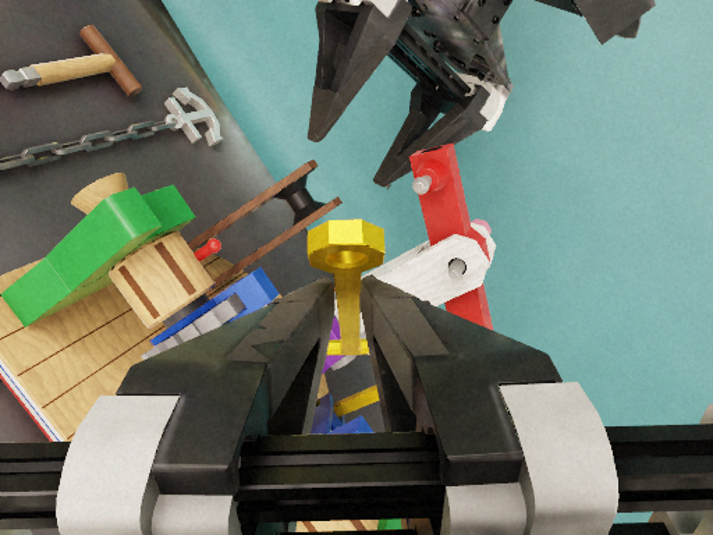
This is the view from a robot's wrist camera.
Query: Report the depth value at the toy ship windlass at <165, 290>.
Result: I'd say 269 mm.
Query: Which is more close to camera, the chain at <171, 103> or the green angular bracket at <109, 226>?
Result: That's the green angular bracket.
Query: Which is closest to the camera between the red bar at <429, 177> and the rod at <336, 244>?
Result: The rod.
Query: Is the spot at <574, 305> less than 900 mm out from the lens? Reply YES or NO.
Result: YES
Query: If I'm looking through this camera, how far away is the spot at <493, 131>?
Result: Close to 488 mm.
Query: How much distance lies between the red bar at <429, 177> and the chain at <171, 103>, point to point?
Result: Just about 329 mm.
